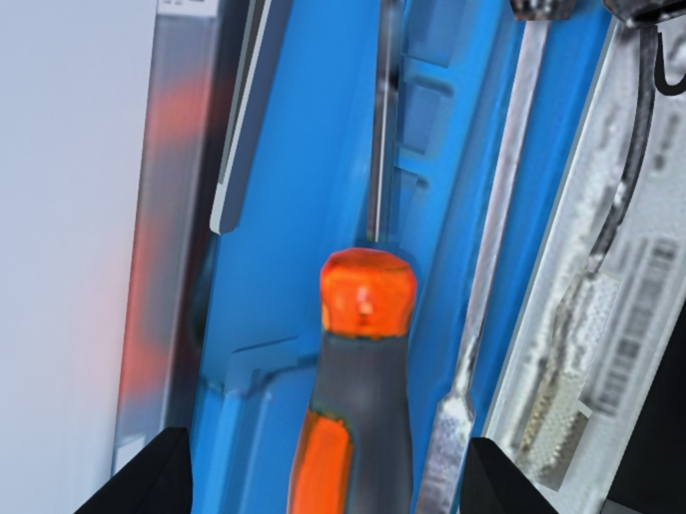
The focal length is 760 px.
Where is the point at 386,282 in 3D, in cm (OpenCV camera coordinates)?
(0.8, 0.5, 14.4)

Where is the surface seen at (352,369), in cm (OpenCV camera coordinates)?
(0.2, 2.2, 14.8)

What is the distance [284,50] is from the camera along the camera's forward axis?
0.163m

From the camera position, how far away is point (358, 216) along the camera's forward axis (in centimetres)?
16.1

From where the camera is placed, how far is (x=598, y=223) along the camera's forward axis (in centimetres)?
13.7

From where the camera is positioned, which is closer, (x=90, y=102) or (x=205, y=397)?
(x=90, y=102)

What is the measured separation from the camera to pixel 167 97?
0.512ft

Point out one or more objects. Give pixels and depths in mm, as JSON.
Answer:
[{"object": "metal spudger", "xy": [448, 428], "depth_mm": 159}, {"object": "orange screwdriver", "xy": [339, 488], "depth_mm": 150}]

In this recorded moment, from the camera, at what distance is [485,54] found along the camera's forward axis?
0.139 meters

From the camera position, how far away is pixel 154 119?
15.6 cm

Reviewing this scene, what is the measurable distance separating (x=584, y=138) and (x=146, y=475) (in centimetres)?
9.1

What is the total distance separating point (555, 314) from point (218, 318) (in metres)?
0.086

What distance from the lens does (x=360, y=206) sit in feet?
0.526

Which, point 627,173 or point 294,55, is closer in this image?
point 627,173

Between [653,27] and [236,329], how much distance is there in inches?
4.51

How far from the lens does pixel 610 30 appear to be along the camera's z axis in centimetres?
12.5

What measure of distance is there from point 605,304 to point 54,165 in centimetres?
10.5

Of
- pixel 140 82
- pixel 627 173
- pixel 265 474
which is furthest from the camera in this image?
pixel 265 474
